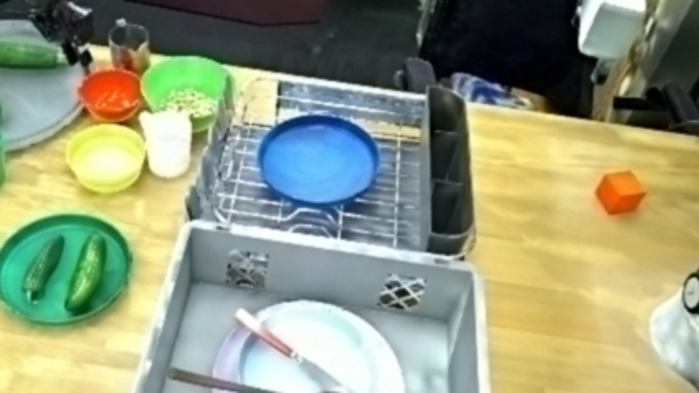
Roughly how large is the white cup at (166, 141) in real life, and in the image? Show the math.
Physical span: about 10.7 cm
Opposite edges: (164, 111), (169, 178)
Span in the image = sqrt((169 - 164)^2 + (178 - 111)^2) = 67 px
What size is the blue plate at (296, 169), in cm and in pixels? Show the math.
Physical span: about 18.8 cm
Opposite edges: (256, 160), (381, 160)
Span in the image = 381 - 256 = 125 px
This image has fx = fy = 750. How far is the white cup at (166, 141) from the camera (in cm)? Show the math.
Distance from the camera = focal length * physical span / span in the image = 750 * 10.7 / 67 = 119.8 cm
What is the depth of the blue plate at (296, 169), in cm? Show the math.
Distance from the camera = focal length * physical span / span in the image = 750 * 18.8 / 125 = 112.8 cm
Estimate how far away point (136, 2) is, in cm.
281.3
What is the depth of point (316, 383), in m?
0.968
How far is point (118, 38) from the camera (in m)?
1.343
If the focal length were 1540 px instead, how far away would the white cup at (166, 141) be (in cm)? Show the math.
Distance from the camera = focal length * physical span / span in the image = 1540 * 10.7 / 67 = 245.9 cm
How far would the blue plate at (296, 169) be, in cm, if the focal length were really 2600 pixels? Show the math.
Distance from the camera = focal length * physical span / span in the image = 2600 * 18.8 / 125 = 391.0 cm
